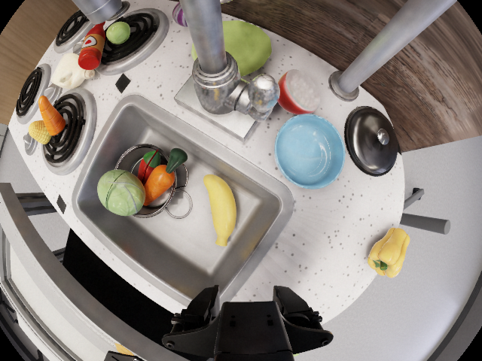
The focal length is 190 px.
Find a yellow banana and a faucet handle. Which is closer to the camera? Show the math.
Yellow banana: pixel (226, 200), depth ≈ 23.9 cm
Faucet handle: pixel (261, 95), depth ≈ 10.9 cm
Comparison: 10.9 < 23.9
Answer: faucet handle
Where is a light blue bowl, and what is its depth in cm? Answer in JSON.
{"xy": [300, 148], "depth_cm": 20.5}
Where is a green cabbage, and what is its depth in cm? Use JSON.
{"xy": [118, 196], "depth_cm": 19.4}
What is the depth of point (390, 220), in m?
0.206
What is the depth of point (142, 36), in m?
0.197
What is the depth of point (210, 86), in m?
0.139
